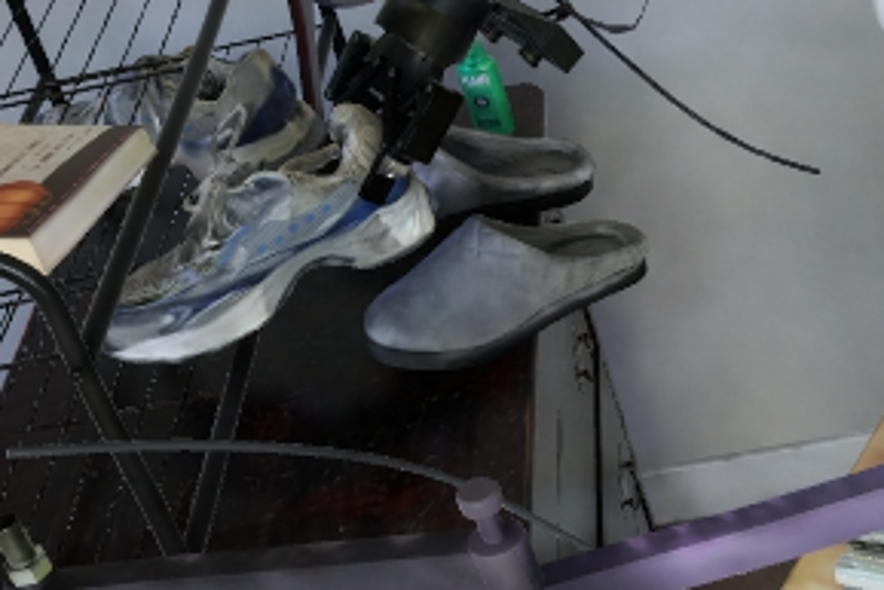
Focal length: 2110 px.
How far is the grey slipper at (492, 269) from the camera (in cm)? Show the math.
Physical span ≈ 11.3 cm
Endpoints: (466, 220), (531, 338)
Span in pixels = √((531 − 466)² + (338 − 220)²) = 135 px
Distance from the camera = focal length × physical span / span in pixels = 2110 × 11.3 / 135 = 176.6 cm
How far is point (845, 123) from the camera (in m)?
2.463
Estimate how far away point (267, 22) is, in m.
2.369
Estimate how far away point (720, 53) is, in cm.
240.8
